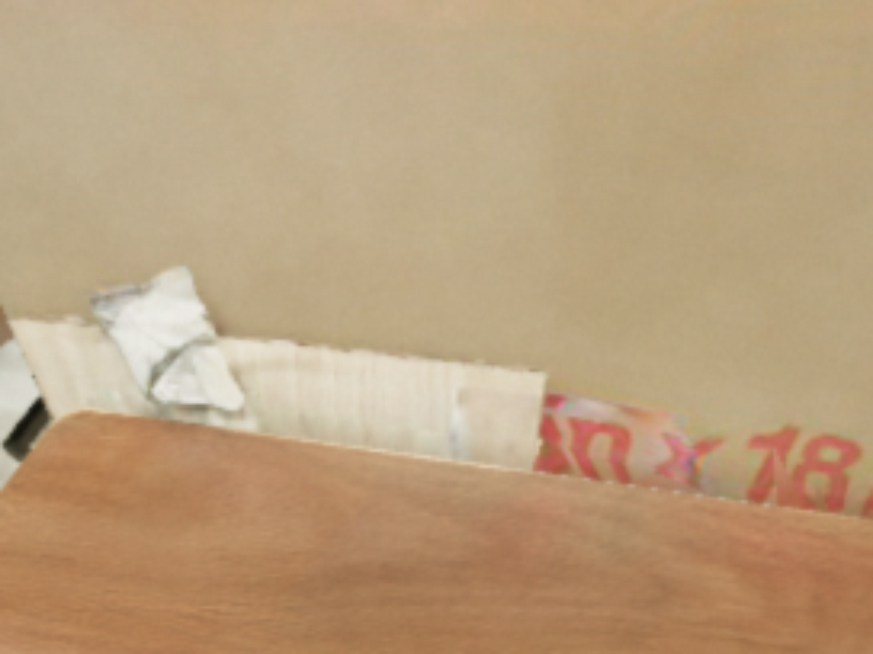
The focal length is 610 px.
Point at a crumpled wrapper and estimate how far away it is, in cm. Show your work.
Location: (171, 302)
Edge pixels: (138, 285), (191, 403)
Size in the image = √((191 − 138)² + (403 − 285)²) = 129 px
Physical size ≈ 4.9 cm
Depth = focal length × physical size / size in the image = 610 × 4.9 / 129 = 23.2 cm
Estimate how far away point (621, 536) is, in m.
0.211
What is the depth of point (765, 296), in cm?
19.5
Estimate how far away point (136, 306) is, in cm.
23.7
